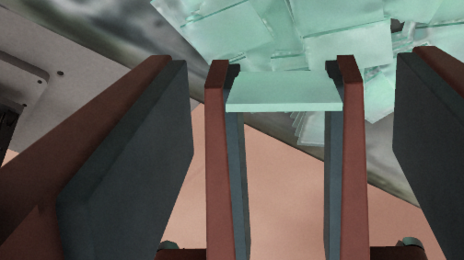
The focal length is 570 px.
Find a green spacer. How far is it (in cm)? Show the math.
Location: (301, 86)
Endpoints: (230, 91), (336, 90)
Apparent span = √((336 - 230)² + (91 - 90)²) = 106 px
Real span ≈ 2.4 cm
Depth = focal length × real span / apparent span = 570 × 2.4 / 106 = 12.9 cm
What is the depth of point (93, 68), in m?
0.77
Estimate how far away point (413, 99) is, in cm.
9.1
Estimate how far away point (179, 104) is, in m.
0.10
